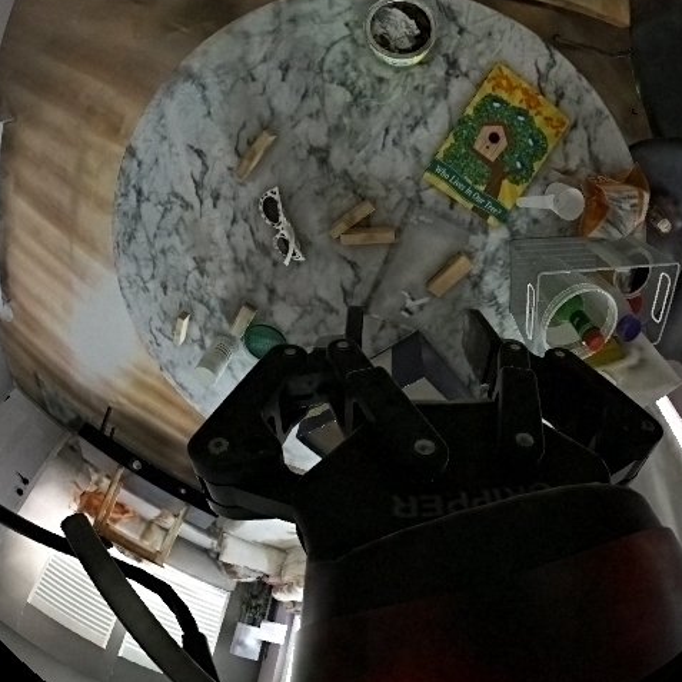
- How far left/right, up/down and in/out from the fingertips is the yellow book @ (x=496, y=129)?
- Right by 15.6 centimetres / up by 13.6 centimetres / forward by 29.1 centimetres
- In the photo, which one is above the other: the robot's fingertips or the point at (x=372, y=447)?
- The robot's fingertips
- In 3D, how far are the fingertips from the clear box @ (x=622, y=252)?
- 41.3 centimetres
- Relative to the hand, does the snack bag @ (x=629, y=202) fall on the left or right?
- Right
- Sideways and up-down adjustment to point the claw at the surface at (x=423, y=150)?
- Right by 6.0 centimetres / up by 9.9 centimetres
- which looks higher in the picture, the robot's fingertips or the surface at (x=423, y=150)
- The surface at (x=423, y=150)
